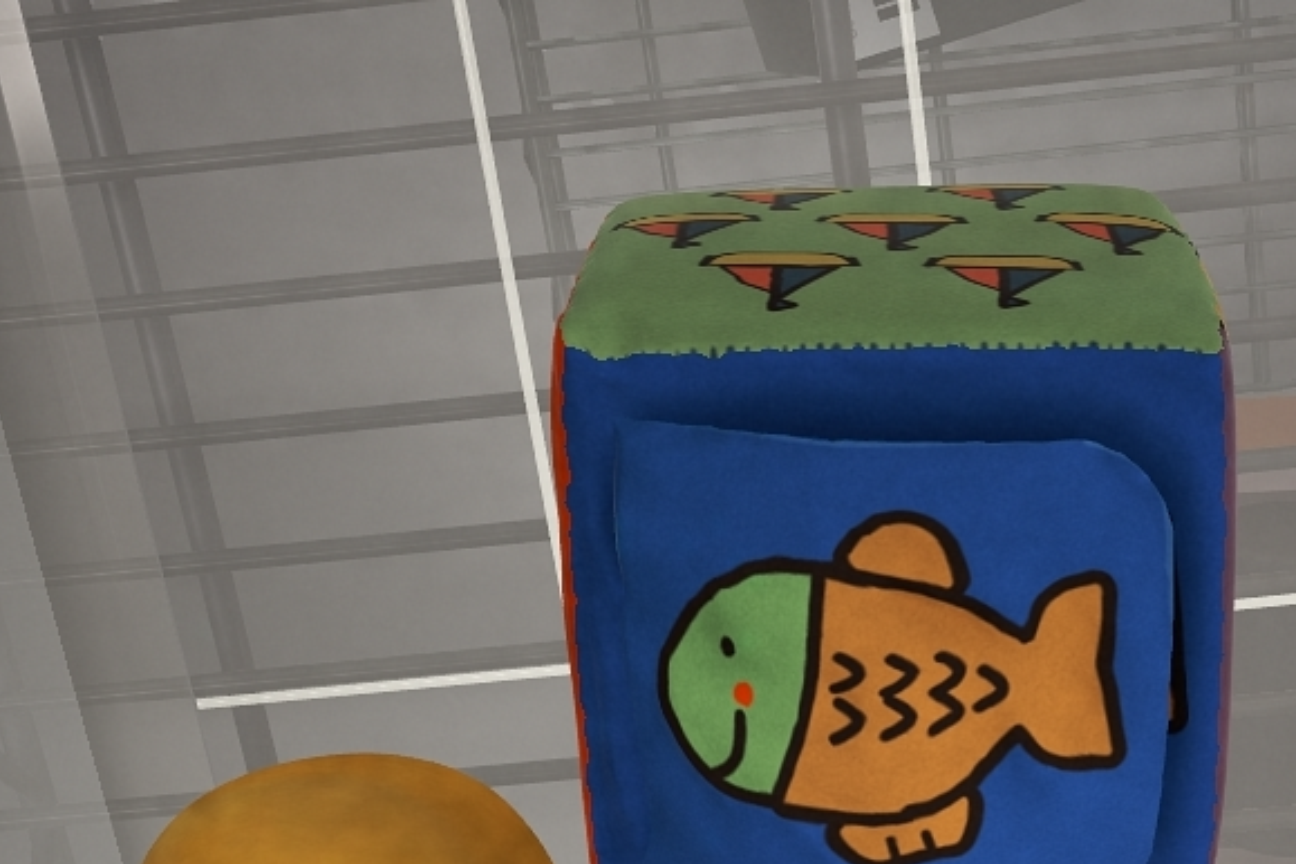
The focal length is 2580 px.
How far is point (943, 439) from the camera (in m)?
0.289
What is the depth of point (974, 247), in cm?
31.3
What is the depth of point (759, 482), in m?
0.284
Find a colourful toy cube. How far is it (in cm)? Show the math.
Pixel: (789, 500)
Opposite edges: (562, 581), (1235, 566)
Apparent size = sqrt((1235 - 562)^2 + (581 - 566)^2) = 673 px
Physical size: about 7.8 cm
Distance from the camera = focal length * physical size / apparent size = 2580 * 7.8 / 673 = 29.9 cm
